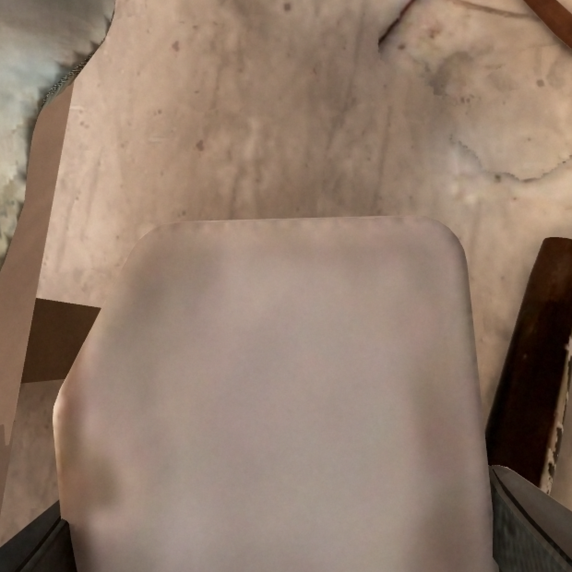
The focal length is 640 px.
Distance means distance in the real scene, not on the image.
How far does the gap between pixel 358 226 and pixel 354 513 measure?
0.121ft

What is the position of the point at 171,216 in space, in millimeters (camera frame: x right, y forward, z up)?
(-68, 379, 41)

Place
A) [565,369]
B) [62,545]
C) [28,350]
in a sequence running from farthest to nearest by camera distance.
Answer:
[565,369], [28,350], [62,545]

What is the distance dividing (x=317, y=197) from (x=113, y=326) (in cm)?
30.8

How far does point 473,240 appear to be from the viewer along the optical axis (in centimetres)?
38.0

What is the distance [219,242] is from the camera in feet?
0.268

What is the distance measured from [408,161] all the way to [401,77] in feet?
0.173

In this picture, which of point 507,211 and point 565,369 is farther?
point 507,211

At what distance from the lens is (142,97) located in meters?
0.386

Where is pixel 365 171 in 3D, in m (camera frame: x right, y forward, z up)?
(0.048, 0.383, 0.069)

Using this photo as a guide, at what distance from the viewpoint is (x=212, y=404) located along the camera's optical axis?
0.082m

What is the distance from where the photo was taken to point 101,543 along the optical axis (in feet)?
0.270

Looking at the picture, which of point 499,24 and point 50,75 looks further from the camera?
point 499,24

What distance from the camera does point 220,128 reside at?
38.4 centimetres

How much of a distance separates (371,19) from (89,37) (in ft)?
1.043

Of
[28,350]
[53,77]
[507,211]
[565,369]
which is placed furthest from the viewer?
[507,211]

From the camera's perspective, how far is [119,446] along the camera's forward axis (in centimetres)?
8.2

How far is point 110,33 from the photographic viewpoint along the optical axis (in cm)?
39.0

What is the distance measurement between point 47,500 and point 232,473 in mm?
322

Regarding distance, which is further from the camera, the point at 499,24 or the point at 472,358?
the point at 499,24

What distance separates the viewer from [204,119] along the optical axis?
385 mm

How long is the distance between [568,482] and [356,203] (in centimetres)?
20.1

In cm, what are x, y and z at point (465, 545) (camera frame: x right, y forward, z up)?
(2.3, 8.3, -3.4)
